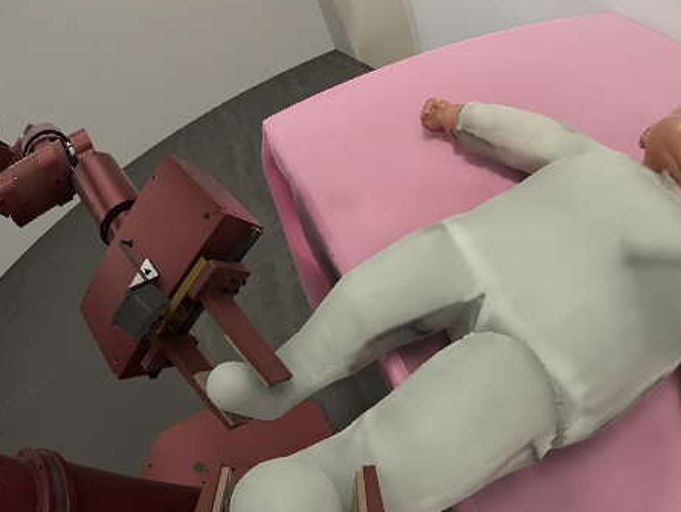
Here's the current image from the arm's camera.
I'm checking: the baby doll at pixel (570, 278) further than 10 inches from the camera?
A. No B. Yes
Answer: A
what depth is the surface at (135, 495) at
A. 6.3 inches B. 13.4 inches
Answer: B
Compute the depth of the surface at (484, 476) in camera coordinates.
A. 6.4 inches B. 3.1 inches C. 4.5 inches
Answer: C
Okay, how far behind the surface at (507, 392) does the surface at (617, 202) sit?
A. 1.8 inches B. 9.1 inches C. 3.1 inches D. 5.3 inches
Answer: A
Report the depth value at the surface at (168, 158).
A. 8.3 inches B. 15.3 inches
Answer: A
